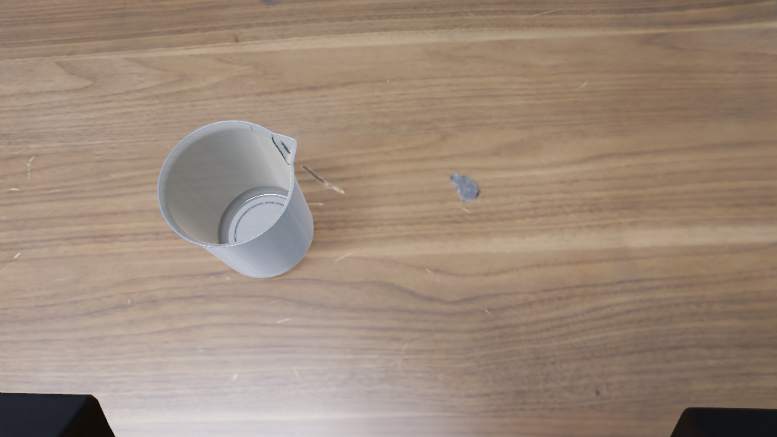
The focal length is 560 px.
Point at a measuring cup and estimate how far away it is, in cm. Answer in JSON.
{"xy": [203, 194], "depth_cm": 36.4}
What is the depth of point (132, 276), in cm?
39.5
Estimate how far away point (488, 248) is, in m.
0.391
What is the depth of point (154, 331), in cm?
38.2
